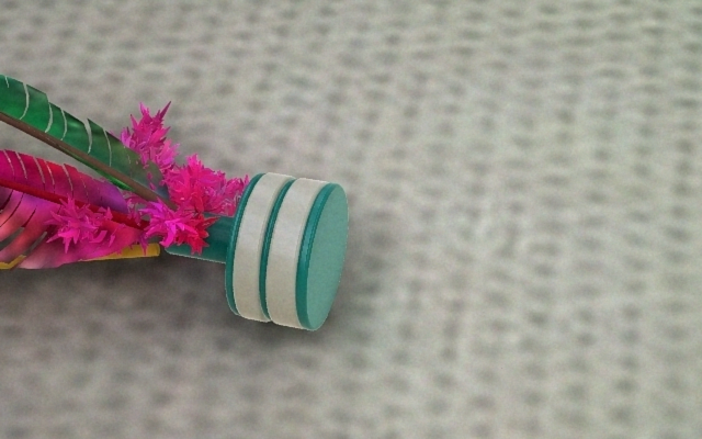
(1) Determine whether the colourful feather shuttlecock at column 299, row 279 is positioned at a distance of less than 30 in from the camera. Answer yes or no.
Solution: Yes
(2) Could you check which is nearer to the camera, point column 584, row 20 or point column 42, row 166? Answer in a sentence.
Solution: For point column 584, row 20 versus point column 42, row 166, closer to the camera is point column 42, row 166.
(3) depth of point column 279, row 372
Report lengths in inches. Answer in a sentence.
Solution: Point column 279, row 372 appears at a camera distance of 15.4 in.
